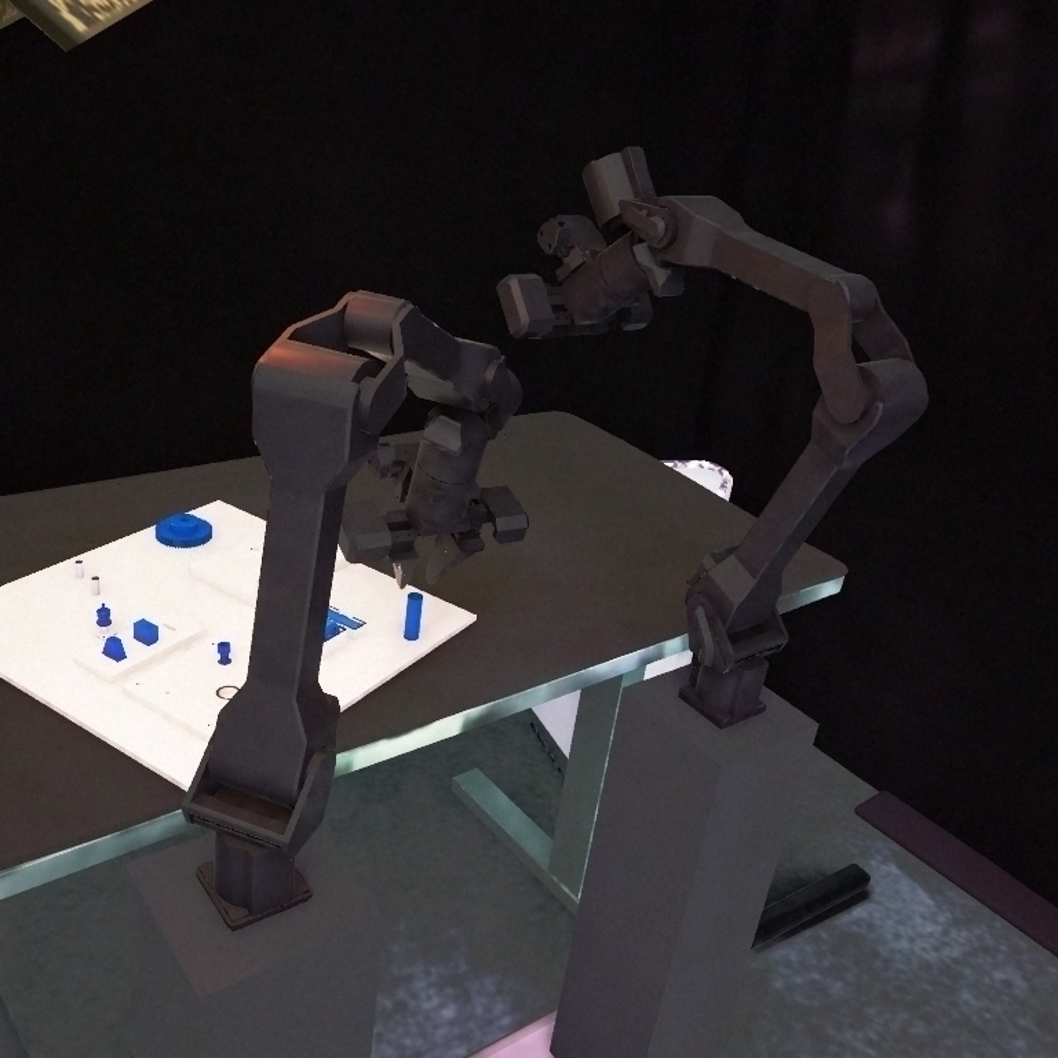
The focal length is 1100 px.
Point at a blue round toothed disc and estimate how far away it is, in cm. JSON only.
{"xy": [166, 535], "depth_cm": 122.7}
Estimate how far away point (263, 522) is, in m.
1.305
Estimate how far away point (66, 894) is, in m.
1.752
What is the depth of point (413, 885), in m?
1.867
